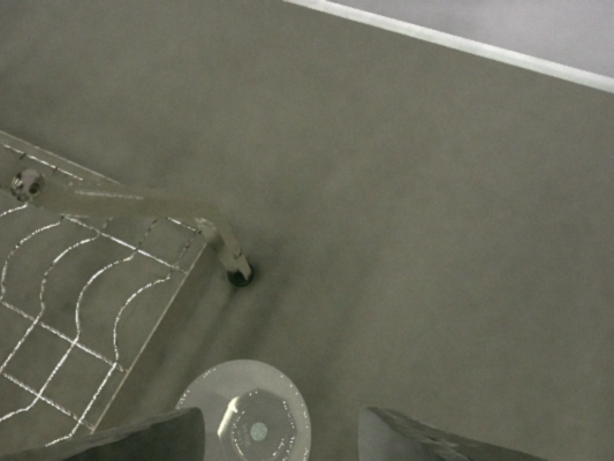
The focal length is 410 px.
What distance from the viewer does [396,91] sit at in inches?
18.24

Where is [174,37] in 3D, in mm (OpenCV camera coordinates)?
(-164, -239, 511)

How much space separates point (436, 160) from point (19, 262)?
0.419 m

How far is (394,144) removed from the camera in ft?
1.421

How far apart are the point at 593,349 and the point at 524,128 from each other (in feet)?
0.740

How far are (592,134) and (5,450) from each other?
60.7 centimetres

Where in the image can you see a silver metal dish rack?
[118,199]

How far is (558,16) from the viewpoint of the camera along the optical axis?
1.460 feet

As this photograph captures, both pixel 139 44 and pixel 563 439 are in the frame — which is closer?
pixel 563 439

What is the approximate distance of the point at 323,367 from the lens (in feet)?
1.121

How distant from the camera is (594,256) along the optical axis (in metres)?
0.375

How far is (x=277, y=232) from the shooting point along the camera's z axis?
1.295ft

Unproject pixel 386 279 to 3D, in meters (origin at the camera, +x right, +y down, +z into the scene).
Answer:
(0.071, 0.044, 0.372)

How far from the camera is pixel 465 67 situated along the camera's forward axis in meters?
0.475

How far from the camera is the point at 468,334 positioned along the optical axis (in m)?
0.349

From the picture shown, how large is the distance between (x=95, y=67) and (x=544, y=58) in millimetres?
534

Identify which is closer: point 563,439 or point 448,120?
point 563,439
